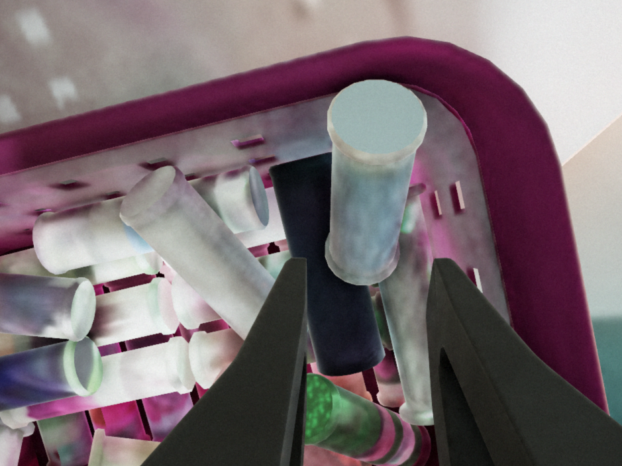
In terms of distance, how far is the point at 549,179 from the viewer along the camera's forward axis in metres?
0.128

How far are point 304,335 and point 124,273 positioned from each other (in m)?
0.103

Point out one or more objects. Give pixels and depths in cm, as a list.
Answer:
- light grey spool (230, 288): 16.8 cm
- blue-grey spool (367, 228): 14.3 cm

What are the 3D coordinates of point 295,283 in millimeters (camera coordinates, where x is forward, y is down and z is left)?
(113, 8, 2)

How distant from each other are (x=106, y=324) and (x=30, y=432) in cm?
5.2

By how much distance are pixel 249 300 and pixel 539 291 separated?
0.068 metres

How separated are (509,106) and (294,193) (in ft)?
0.189

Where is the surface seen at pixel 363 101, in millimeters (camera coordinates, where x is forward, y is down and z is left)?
(126, -22, -9)

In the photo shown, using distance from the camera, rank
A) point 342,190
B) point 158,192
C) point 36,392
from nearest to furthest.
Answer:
point 342,190, point 158,192, point 36,392

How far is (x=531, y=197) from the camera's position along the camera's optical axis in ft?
0.424

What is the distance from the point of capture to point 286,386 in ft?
0.284

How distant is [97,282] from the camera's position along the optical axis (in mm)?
202

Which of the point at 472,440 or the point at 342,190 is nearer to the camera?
the point at 472,440

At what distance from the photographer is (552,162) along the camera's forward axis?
12.8 centimetres

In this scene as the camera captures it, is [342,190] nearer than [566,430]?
No

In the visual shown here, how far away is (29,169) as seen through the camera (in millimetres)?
150

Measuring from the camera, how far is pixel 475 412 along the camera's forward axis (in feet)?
0.314

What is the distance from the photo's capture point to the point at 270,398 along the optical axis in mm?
84
